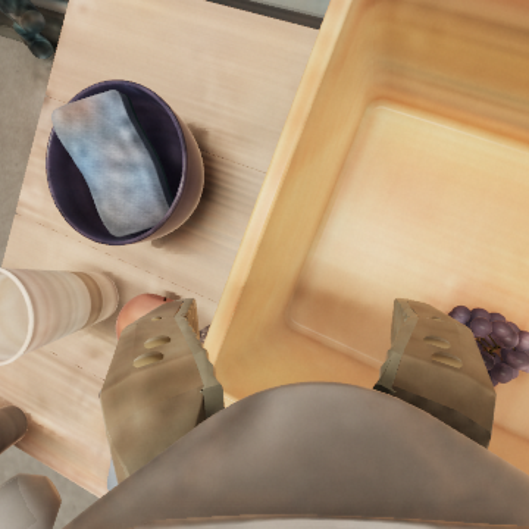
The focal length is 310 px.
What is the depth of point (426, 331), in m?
0.093
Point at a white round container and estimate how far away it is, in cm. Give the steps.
Position in the image: (59, 309)
Edge pixels: (32, 350), (37, 269)
Size in the image = √((37 − 32)² + (350 − 269)²) = 81 px
Actual size ≈ 7.4 cm
Depth = focal length × actual size / size in the image = 310 × 7.4 / 81 = 28.3 cm
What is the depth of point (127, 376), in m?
0.068
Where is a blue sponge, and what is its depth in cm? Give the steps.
Position in the image: (121, 191)
Edge pixels: (84, 177), (152, 144)
Size in the image = √((152 − 84)² + (177 − 144)²) = 76 px
Actual size ≈ 6.8 cm
Depth = focal length × actual size / size in the image = 310 × 6.8 / 76 = 27.7 cm
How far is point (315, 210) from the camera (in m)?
0.278
